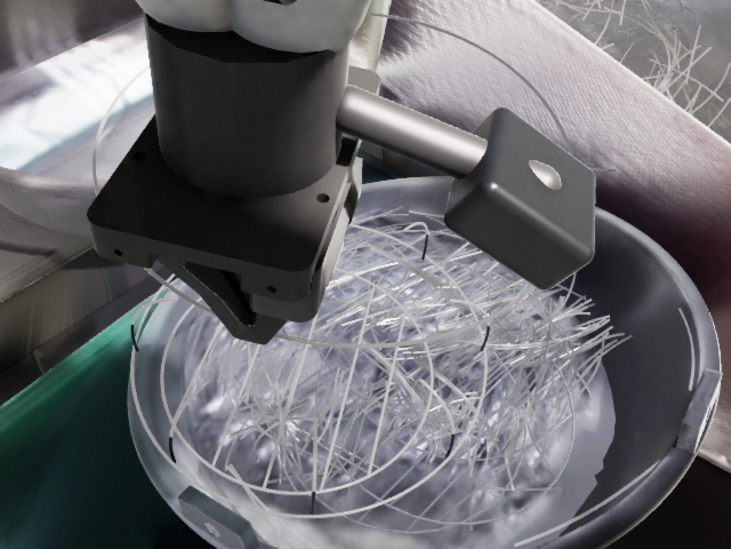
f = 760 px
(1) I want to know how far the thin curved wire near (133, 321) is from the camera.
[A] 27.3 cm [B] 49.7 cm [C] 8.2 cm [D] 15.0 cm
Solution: B
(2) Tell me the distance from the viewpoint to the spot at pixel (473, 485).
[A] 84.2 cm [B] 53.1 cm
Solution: B
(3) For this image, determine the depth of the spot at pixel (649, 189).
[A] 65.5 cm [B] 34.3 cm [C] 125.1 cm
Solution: A
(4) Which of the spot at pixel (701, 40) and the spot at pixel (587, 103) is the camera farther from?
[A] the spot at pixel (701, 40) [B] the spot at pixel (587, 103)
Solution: A
